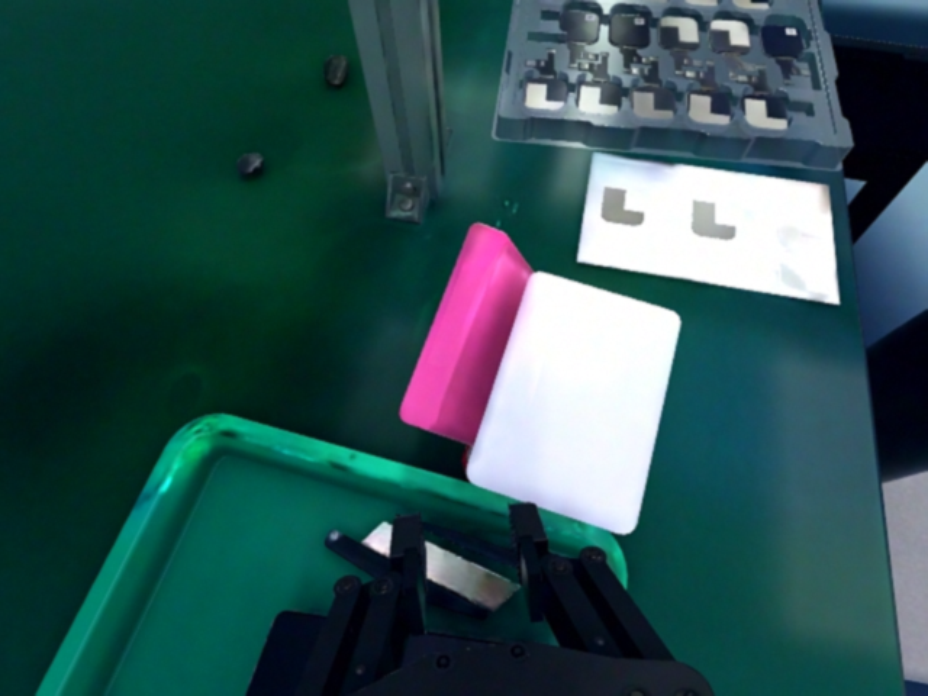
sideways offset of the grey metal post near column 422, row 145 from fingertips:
0.4 in to the left
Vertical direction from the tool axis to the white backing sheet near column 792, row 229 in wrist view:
up
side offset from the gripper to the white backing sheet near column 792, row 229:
10.8 in to the right
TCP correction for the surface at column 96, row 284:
10.3 in to the left / 0.2 in up
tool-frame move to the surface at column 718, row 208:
8.8 in to the right / 2.2 in up / 11.0 in forward
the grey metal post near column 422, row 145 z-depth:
15.1 in
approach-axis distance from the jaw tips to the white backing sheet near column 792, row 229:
10.1 in
